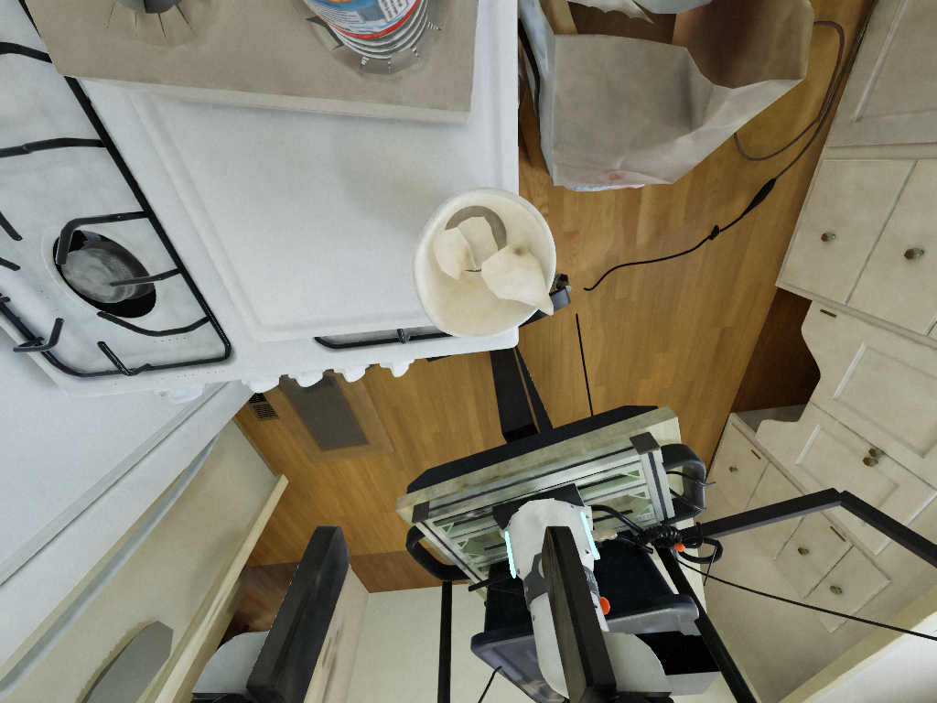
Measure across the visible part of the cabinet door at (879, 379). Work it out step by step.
Actual span ≈ 37.2 cm
Edges: (858, 434), (898, 334)
Span in the image = sqrt((898 - 858)^2 + (434 - 334)^2) = 108 px
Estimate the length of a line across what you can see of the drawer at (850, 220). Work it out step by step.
Actual span ≈ 25.7 cm
Edges: (807, 204), (882, 232)
Span in the image = sqrt((882 - 807)^2 + (232 - 204)^2) = 80 px
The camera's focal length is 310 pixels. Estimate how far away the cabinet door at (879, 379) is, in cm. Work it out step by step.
Depth = focal length * actual span / span in the image = 310 * 37.2 / 108 = 106.8 cm
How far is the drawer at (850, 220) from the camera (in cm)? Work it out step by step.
Depth = focal length * actual span / span in the image = 310 * 25.7 / 80 = 99.6 cm
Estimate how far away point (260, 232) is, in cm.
27.7
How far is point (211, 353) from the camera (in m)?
0.398
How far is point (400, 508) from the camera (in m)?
0.685
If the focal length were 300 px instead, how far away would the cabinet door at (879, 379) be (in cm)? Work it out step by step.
Depth = focal length * actual span / span in the image = 300 * 37.2 / 108 = 103.3 cm
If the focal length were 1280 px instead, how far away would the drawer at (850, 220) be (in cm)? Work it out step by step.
Depth = focal length * actual span / span in the image = 1280 * 25.7 / 80 = 411.2 cm
